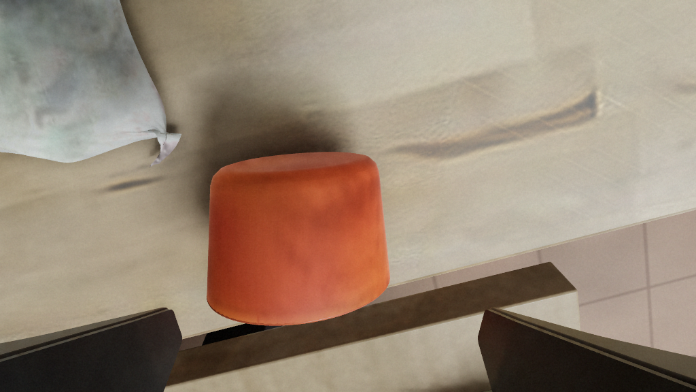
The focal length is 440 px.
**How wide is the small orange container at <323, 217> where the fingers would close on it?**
approximately 0.064 m

